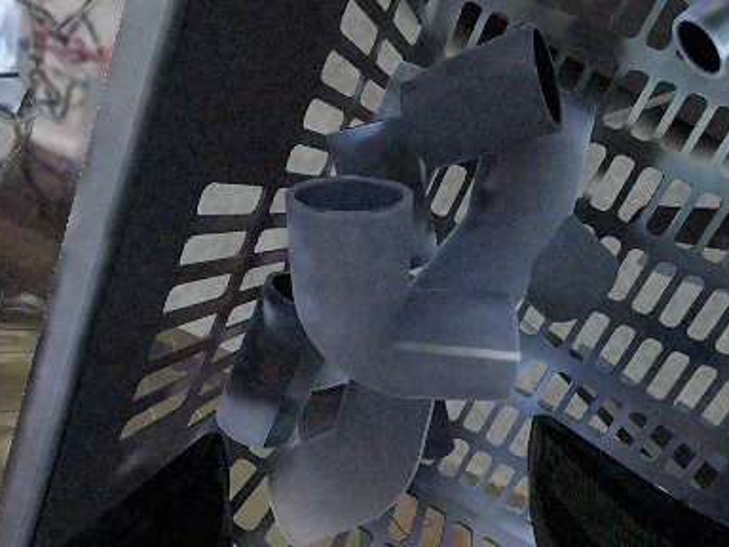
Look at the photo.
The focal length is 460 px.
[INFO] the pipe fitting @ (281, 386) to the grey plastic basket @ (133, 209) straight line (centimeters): 12
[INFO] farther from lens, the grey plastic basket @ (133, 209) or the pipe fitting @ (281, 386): pipe fitting
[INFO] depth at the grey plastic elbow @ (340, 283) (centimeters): 16
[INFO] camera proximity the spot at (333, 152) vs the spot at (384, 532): spot at (333, 152)
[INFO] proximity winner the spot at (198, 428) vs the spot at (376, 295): spot at (376, 295)
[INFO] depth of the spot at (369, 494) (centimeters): 21
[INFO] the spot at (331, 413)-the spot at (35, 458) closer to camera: spot at (35, 458)
